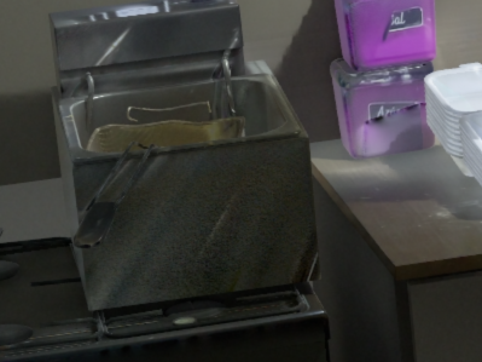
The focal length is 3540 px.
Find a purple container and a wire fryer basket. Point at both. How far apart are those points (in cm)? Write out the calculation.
Purple container: pixel (363, 136), depth ~ 445.7 cm
Wire fryer basket: pixel (178, 134), depth ~ 426.0 cm
Gap across the image ~ 21.9 cm
Depth gap = 445.7 - 426.0 = 19.7 cm
Total distance = sqrt(gap across the image**2 + depth gap**2) = sqrt(21.9**2 + 19.7**2) = 29.5 cm
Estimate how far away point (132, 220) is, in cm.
401.7
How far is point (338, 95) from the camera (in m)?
4.479
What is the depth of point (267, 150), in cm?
402.5
